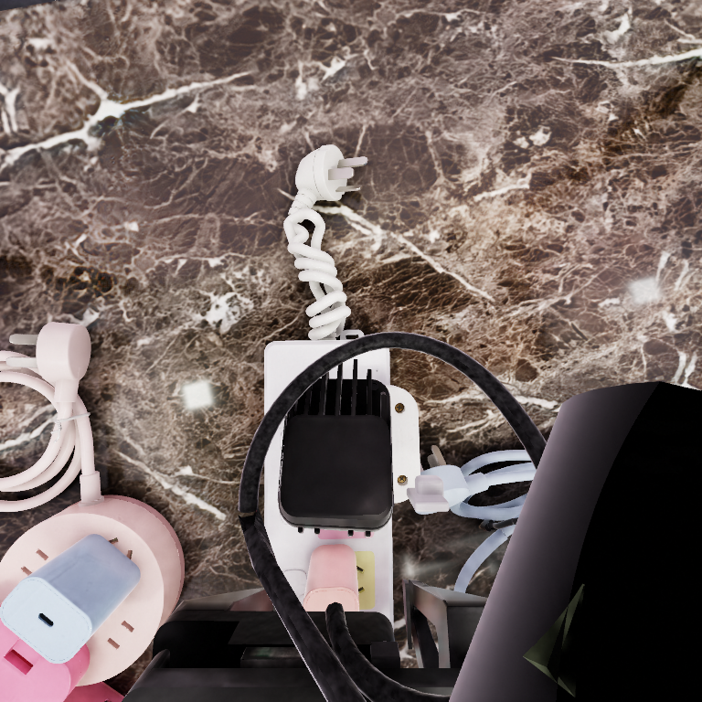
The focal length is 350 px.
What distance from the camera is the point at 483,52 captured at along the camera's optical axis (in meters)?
0.258

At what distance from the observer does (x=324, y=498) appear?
0.317ft

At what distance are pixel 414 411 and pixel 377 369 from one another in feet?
0.116

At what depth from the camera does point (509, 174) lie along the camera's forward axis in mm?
255

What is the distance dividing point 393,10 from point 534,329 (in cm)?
25.5

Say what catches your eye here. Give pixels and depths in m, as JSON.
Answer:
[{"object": "white long power strip", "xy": [323, 183], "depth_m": 0.223}, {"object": "light blue plug", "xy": [77, 611], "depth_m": 0.166}]

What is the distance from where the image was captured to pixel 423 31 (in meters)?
0.257

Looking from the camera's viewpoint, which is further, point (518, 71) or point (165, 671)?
point (518, 71)

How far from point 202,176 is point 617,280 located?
308 millimetres

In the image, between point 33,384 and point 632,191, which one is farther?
point 632,191

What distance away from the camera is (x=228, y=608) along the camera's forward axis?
0.364 ft

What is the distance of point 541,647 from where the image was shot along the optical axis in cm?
1.3

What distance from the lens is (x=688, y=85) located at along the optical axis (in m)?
0.263

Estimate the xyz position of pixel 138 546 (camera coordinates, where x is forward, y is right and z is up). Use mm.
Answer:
(209, -127, -117)

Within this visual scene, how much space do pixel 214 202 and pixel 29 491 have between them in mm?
233

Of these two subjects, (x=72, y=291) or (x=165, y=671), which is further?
(x=72, y=291)

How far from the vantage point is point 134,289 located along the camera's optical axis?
24.3 cm

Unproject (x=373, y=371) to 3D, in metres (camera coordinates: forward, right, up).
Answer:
(0.215, 0.014, -0.013)
